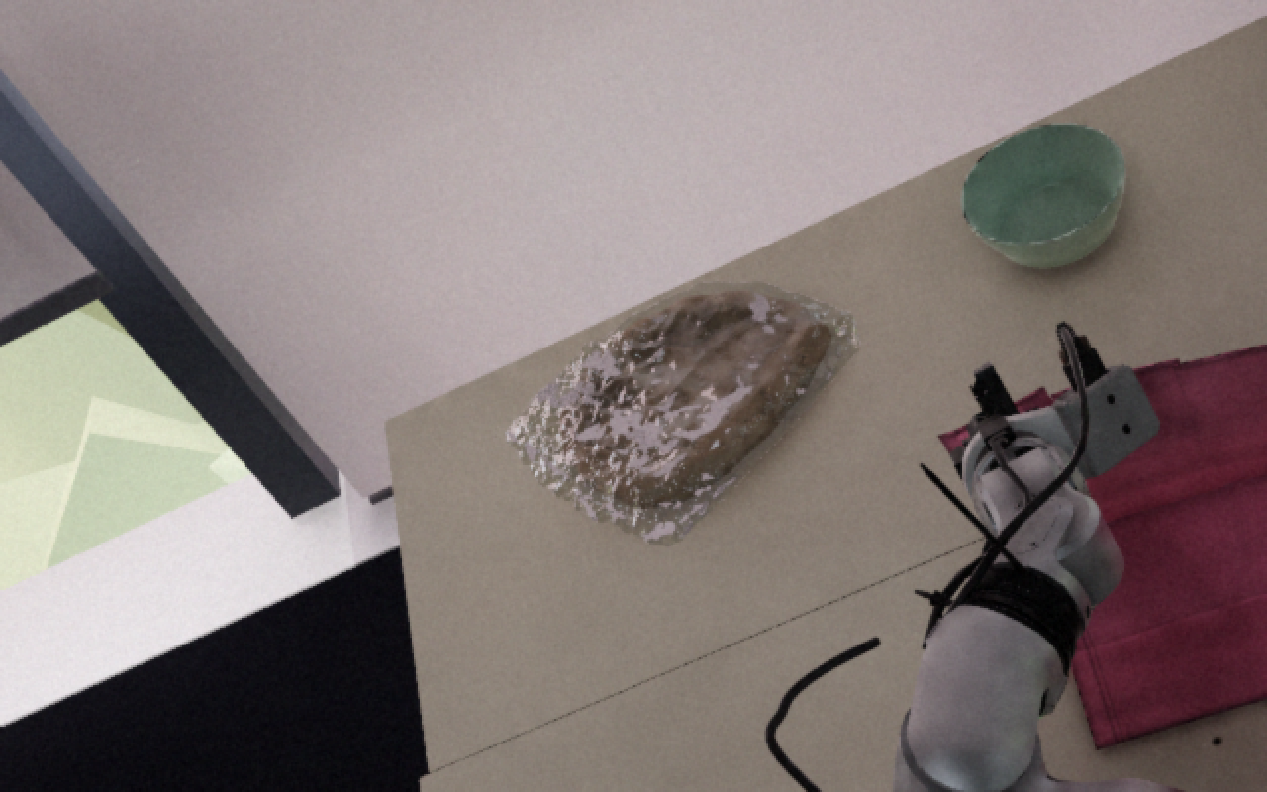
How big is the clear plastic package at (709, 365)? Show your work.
Actual size ≈ 25.3 cm
Opposite edges: (573, 502), (784, 291)
Apparent size = sqrt((784 - 573)^2 + (502 - 291)^2) = 298 px
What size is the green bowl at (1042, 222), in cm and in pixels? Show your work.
Actual size ≈ 13.6 cm
Opposite edges: (962, 195), (1122, 195)
Apparent size = 1122 - 962 = 160 px
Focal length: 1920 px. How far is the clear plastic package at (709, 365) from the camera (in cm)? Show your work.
Distance = focal length * actual size / apparent size = 1920 * 25.3 / 298 = 163.0 cm
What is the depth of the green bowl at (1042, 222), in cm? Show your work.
Distance = focal length * actual size / apparent size = 1920 * 13.6 / 160 = 163.2 cm
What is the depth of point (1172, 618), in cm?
132.4
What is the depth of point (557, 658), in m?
1.535
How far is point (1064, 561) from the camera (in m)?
0.974
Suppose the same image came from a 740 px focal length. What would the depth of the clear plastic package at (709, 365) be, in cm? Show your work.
Distance = focal length * actual size / apparent size = 740 * 25.3 / 298 = 62.8 cm
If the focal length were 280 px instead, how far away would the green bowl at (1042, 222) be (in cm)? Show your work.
Distance = focal length * actual size / apparent size = 280 * 13.6 / 160 = 23.8 cm
